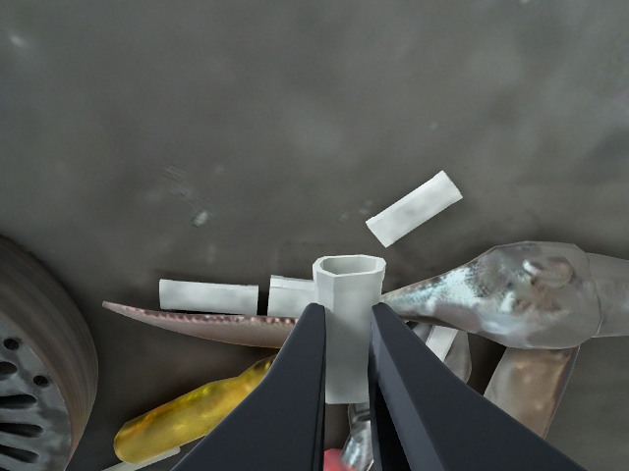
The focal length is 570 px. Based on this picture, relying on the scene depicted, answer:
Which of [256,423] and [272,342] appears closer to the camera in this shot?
[256,423]

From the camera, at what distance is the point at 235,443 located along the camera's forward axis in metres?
0.058

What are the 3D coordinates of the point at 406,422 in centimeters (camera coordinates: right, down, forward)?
(1.1, 2.3, 7.1)

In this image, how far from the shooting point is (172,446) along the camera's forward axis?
207 mm

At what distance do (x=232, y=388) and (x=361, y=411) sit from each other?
0.155 feet

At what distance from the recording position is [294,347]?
8.3cm

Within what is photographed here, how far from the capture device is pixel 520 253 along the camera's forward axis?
16.6 cm

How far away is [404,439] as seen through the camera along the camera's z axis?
0.072 m

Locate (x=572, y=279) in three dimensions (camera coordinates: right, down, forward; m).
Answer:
(0.073, 0.012, 0.161)

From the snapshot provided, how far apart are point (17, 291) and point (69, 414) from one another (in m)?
0.043

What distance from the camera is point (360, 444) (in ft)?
0.702

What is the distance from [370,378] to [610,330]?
98 mm

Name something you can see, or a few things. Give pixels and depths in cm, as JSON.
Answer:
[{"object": "small white block", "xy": [186, 296], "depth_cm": 18.7}]

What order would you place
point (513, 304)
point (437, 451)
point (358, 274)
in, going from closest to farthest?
point (437, 451) → point (358, 274) → point (513, 304)

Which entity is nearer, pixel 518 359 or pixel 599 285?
pixel 599 285

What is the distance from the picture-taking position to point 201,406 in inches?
7.81

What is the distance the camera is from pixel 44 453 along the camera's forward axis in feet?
0.623

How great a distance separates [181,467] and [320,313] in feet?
0.155
